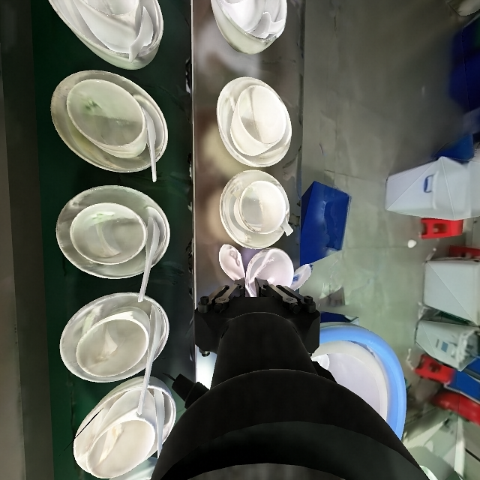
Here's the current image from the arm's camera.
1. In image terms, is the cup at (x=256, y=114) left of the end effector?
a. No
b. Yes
a. No
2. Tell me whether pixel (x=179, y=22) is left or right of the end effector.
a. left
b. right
a. left
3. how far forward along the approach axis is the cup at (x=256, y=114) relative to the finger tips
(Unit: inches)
0.5 in
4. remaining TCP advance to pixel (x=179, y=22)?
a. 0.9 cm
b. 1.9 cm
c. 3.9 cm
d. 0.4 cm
c. 3.9 cm
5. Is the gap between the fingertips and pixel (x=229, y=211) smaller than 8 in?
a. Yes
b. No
a. Yes
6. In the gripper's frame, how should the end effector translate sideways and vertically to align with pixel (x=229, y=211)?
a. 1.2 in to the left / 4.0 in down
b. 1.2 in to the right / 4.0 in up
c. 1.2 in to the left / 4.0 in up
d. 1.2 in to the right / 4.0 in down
c. 1.2 in to the left / 4.0 in up
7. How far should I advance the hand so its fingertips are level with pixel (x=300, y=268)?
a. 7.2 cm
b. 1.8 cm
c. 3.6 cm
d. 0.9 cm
a. 7.2 cm
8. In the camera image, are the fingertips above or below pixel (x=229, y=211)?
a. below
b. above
a. below
